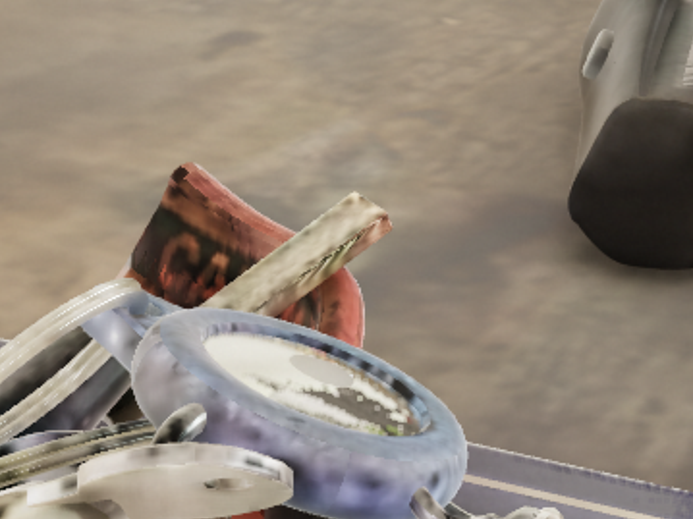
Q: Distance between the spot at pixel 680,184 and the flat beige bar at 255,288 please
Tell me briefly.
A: Around 5.0 inches.
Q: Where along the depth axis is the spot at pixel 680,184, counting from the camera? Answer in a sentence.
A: Its depth is about 18.9 inches.
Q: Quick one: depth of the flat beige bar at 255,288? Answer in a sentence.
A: That's 14.5 inches.
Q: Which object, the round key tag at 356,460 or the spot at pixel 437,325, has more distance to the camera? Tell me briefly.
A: The spot at pixel 437,325.
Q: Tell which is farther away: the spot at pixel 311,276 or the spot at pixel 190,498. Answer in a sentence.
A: My answer is the spot at pixel 311,276.
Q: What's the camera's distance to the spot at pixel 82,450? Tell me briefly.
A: Depth: 12.3 inches.
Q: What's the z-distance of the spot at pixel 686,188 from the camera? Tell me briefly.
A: Close to 18.9 inches.
